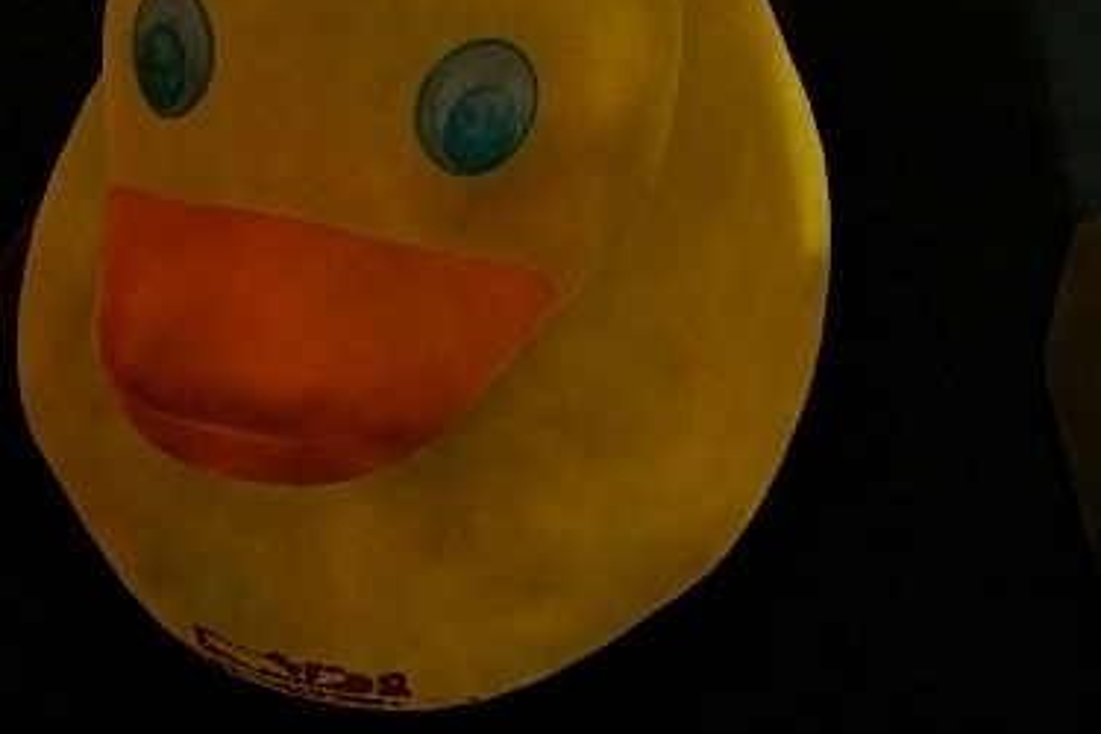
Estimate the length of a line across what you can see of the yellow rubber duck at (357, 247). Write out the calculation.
Actual span ≈ 6.5 cm
Edge pixels: (33, 437), (768, 8)
Apparent span = √((768 − 33)² + (437 − 8)²) = 851 px
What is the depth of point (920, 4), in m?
0.16
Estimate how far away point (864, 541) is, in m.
0.14
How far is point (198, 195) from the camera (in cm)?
8.8
